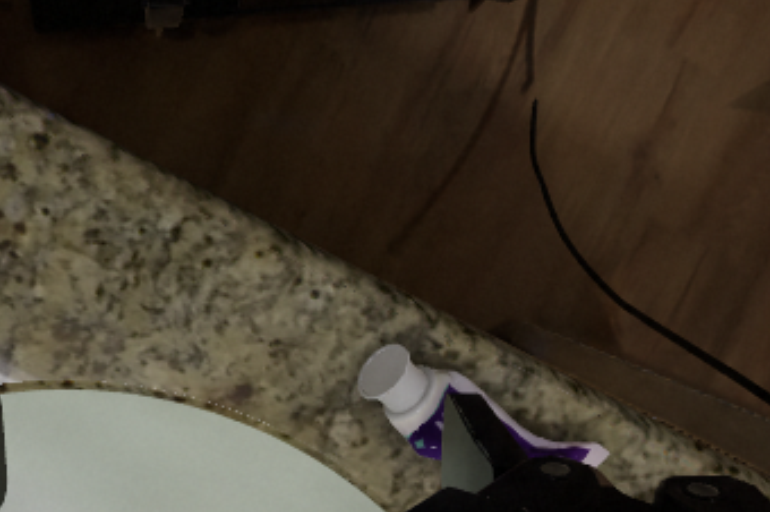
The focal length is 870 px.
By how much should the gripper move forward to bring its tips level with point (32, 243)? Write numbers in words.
ten inches
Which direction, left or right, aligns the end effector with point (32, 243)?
left
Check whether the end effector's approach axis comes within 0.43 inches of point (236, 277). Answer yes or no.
no
